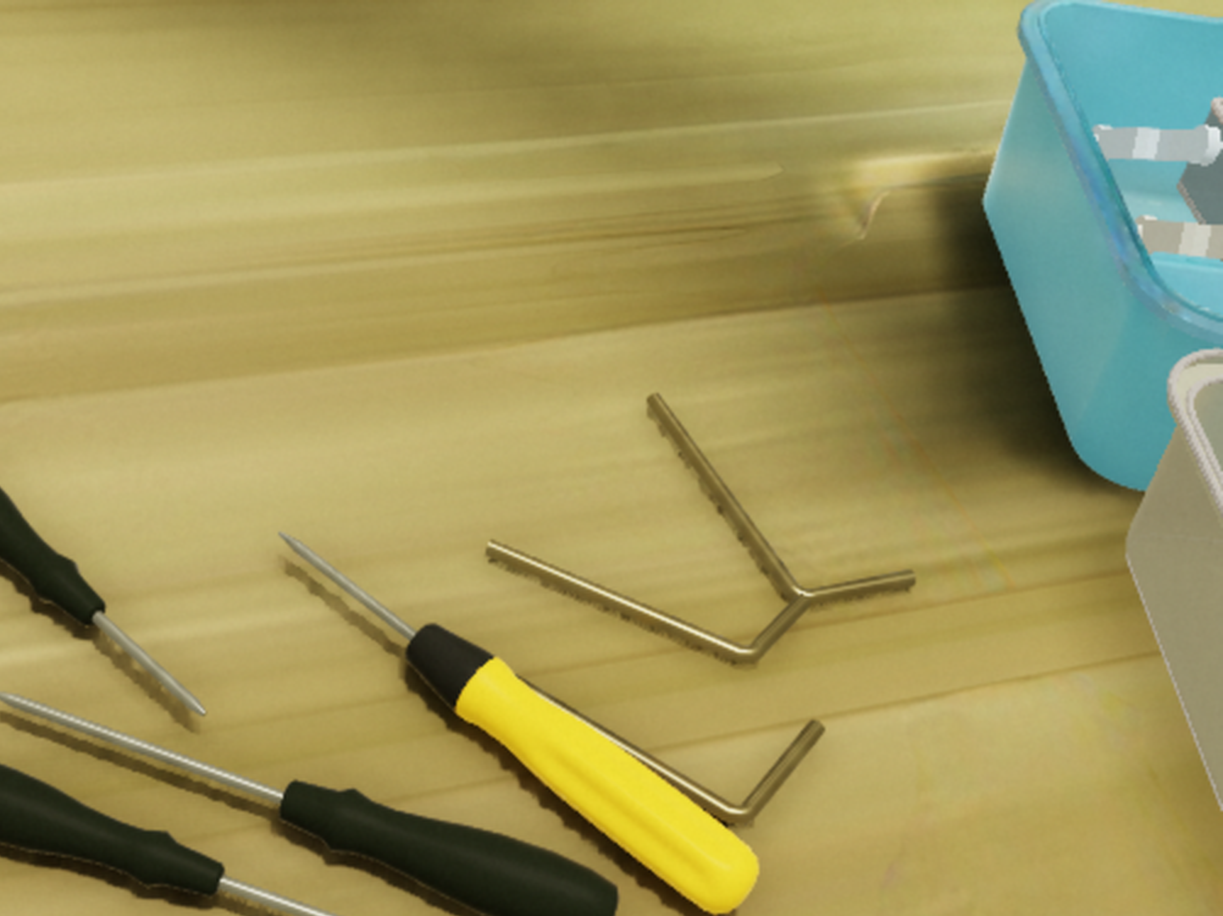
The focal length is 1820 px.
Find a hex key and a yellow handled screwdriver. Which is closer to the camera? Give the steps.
Hex key: pixel (496, 553), depth ~ 46.1 cm
Yellow handled screwdriver: pixel (545, 748), depth ~ 40.8 cm
Compare the depths: 40.8 < 46.1
Closer: yellow handled screwdriver
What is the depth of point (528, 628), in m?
0.450
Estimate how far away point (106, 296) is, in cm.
51.0
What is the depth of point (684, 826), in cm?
39.5
